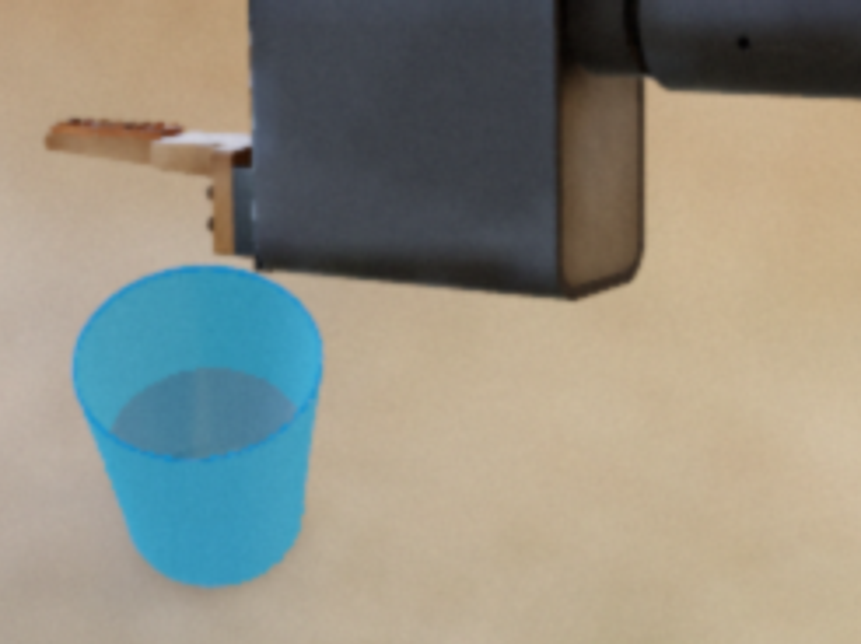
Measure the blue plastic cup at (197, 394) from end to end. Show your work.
Real size: about 10.2 cm
Endpoints: (197, 266), (197, 584)
Apparent size = 584 - 266 = 318 px
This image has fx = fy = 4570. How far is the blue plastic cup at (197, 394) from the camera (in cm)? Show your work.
Distance = focal length * real size / apparent size = 4570 * 10.2 / 318 = 146.6 cm
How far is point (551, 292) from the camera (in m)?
1.116
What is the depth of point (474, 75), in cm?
111.3
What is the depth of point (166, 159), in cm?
118.3
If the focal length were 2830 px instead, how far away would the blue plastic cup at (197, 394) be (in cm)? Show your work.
Distance = focal length * real size / apparent size = 2830 * 10.2 / 318 = 90.8 cm
